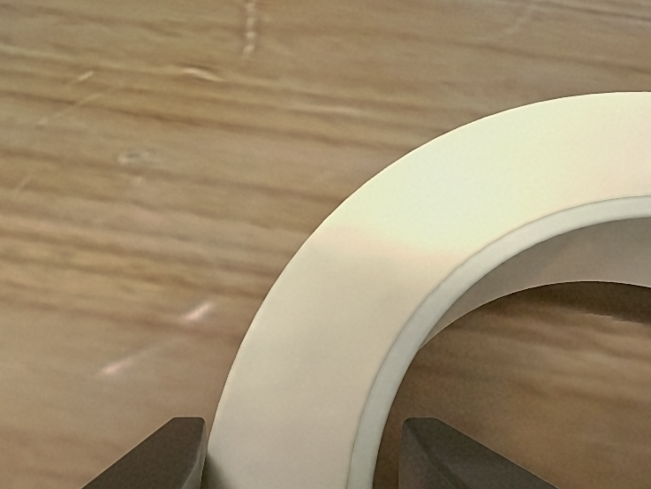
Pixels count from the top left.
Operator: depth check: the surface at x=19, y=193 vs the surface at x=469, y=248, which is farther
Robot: the surface at x=19, y=193
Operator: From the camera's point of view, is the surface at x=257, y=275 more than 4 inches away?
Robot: yes
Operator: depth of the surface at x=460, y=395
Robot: 5.3 inches
